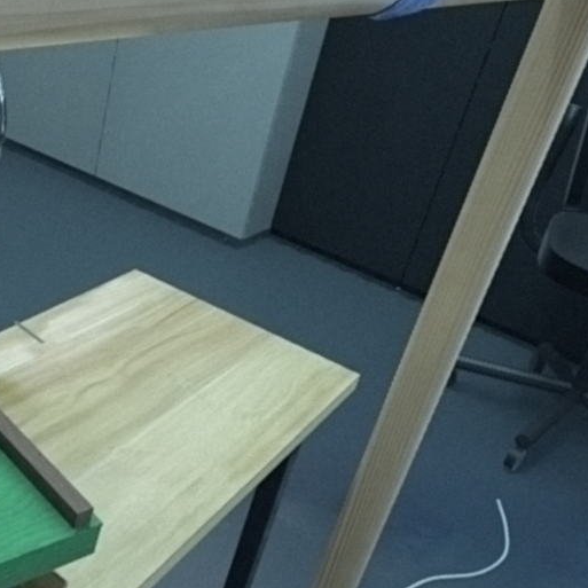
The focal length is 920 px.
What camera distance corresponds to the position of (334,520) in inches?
73.47

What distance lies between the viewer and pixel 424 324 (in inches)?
33.29

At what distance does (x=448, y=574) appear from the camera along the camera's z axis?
5.956 ft

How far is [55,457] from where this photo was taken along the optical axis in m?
0.711

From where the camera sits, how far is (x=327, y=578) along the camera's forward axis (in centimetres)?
96.1

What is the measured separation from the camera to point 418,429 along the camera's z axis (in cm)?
87.4

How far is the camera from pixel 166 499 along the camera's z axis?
705 millimetres
